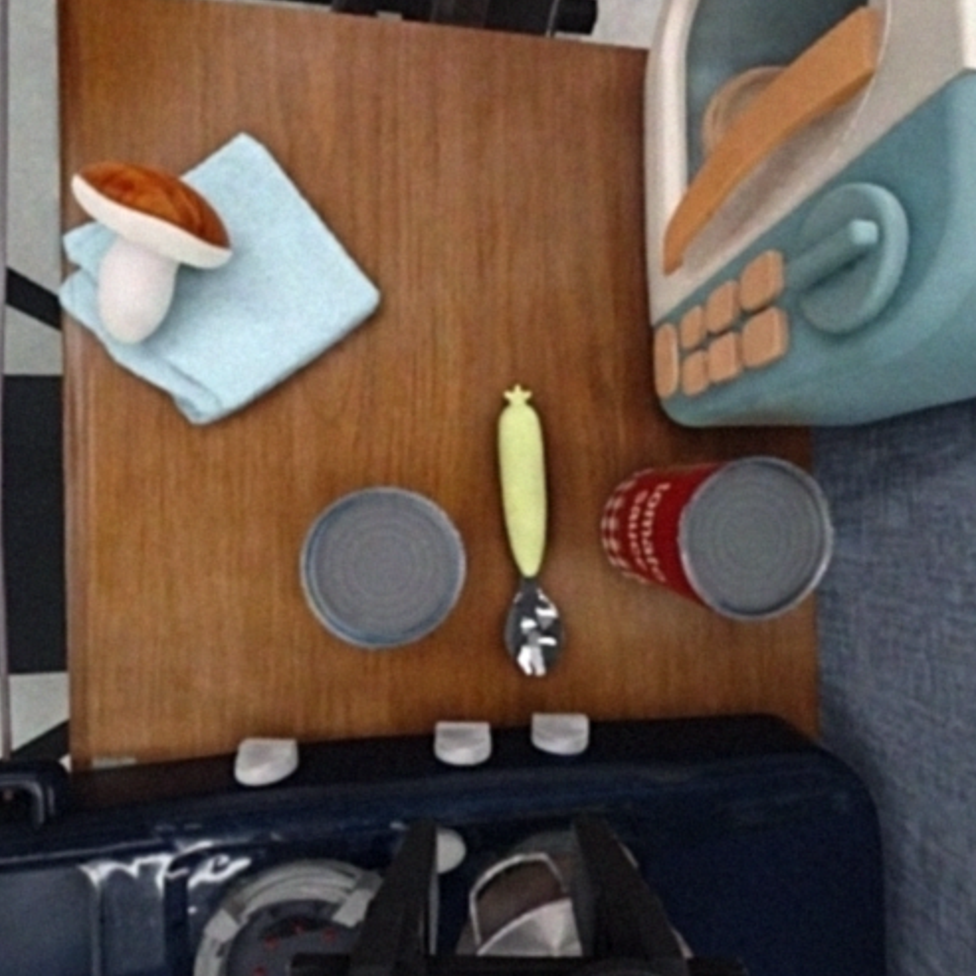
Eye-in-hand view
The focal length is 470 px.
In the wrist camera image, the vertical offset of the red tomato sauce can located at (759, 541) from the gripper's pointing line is 0.092 meters up.
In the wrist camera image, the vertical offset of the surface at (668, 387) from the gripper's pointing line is 0.171 meters up.
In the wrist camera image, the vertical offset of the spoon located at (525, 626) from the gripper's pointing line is 0.042 meters up.
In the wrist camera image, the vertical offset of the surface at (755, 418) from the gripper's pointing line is 0.149 meters up.
